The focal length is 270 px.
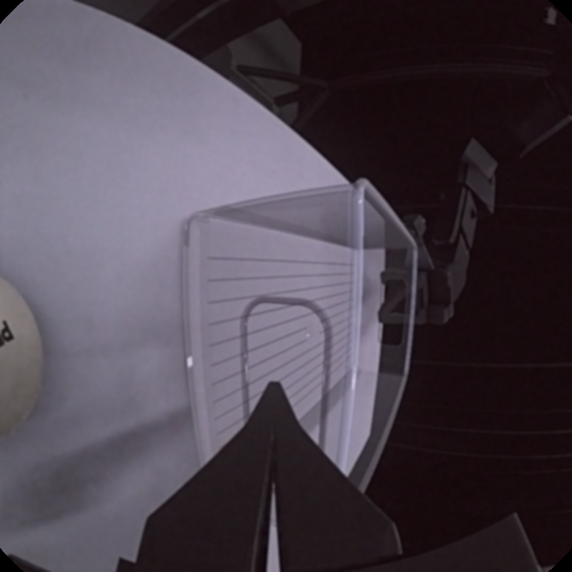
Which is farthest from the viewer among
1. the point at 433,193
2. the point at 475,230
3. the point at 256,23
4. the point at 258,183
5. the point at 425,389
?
the point at 425,389

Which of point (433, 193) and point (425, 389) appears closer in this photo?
point (433, 193)

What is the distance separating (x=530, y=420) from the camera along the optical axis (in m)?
0.890

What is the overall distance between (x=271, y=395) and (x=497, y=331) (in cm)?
144.8

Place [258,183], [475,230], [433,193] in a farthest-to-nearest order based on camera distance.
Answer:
[433,193]
[475,230]
[258,183]

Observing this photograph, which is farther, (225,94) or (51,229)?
(225,94)

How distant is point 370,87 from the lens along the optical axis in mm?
1277

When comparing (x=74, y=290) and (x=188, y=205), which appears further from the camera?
(x=188, y=205)

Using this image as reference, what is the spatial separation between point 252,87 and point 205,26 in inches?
34.61

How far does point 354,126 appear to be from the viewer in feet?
4.310

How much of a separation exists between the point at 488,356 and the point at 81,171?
1.466 m

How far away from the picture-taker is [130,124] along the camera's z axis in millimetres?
79

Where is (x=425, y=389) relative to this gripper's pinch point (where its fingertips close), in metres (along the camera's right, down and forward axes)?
(0.738, 0.499, 1.099)

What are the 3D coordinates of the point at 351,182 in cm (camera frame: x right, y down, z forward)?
(35.2, -56.2, 134.3)

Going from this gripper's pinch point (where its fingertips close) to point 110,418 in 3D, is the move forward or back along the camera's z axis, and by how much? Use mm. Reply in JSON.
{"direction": "back", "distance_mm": 25}

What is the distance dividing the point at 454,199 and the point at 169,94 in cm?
48.0

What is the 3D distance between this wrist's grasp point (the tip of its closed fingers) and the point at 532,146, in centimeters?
60.4

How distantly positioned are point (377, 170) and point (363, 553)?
1483mm

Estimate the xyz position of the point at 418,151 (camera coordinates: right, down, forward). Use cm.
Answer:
(68.4, -69.5, 114.6)

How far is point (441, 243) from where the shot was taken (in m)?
0.376

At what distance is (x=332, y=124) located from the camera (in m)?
1.373

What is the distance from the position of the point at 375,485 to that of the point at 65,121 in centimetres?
152.6

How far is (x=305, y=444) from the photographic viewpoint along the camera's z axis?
0.189ft

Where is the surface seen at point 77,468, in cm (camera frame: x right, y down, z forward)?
(-7.9, 6.9, 6.2)

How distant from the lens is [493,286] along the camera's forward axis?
98.2 cm

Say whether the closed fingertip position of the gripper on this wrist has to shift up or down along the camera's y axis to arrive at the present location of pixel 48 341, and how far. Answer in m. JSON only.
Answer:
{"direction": "up", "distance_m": 0.025}

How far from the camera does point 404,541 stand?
781 millimetres
